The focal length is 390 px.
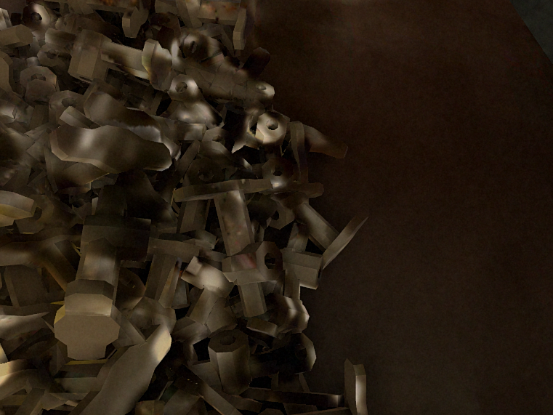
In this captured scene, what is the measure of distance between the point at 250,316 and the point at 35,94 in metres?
0.127

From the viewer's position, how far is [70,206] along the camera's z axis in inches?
5.66

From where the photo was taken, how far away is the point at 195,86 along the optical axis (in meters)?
0.178

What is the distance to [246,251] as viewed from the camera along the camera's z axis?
134 mm

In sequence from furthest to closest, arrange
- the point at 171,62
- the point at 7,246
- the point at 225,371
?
1. the point at 171,62
2. the point at 225,371
3. the point at 7,246

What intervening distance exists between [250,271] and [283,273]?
0.030m

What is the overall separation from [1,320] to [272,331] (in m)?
0.081

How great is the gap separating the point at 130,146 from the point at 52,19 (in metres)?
0.118

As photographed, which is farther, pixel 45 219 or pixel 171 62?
pixel 171 62

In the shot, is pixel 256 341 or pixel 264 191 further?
pixel 264 191

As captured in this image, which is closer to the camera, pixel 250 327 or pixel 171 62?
pixel 250 327

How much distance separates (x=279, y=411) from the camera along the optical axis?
13.1 centimetres

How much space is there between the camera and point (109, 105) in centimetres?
12.9

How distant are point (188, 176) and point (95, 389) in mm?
74

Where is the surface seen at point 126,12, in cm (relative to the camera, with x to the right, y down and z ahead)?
(-6.8, -8.8, 17.5)

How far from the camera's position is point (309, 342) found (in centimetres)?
14.5

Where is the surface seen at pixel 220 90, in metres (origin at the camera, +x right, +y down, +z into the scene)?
(-0.027, -0.056, 0.186)

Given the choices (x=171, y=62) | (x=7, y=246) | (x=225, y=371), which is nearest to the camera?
(x=7, y=246)

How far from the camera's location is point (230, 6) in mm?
187

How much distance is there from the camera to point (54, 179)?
0.138 m

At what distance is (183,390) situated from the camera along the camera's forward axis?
126 mm

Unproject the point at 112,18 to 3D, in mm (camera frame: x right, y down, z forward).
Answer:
(-85, -98, 203)
